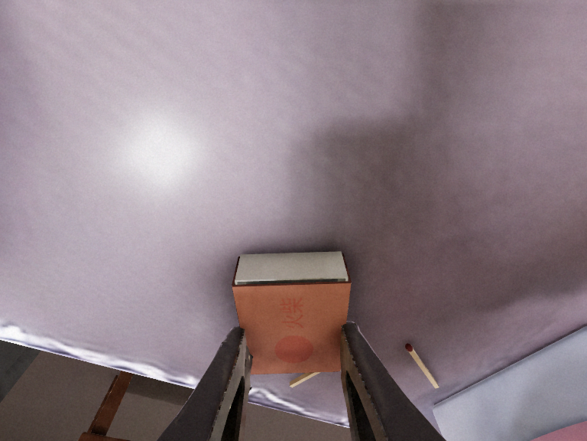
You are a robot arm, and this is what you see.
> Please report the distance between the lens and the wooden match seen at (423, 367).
128 mm.
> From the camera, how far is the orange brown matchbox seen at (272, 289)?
82 mm.
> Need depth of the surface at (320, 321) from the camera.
90 mm.
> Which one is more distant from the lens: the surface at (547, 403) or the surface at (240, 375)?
The surface at (547, 403).
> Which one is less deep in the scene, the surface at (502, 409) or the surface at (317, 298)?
The surface at (317, 298).
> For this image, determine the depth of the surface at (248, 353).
96 mm.
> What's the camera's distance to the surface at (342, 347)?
91 mm.
